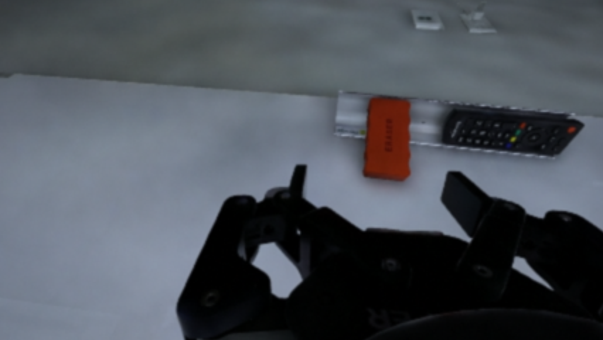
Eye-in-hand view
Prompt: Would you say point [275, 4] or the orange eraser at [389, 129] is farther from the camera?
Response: point [275, 4]

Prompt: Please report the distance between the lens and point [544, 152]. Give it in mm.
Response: 338 mm

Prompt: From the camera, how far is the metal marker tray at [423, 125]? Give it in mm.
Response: 372 mm

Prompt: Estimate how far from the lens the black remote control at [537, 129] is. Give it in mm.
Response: 316 mm

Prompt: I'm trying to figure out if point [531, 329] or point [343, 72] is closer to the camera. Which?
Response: point [531, 329]

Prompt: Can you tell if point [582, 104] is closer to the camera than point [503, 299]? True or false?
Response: false

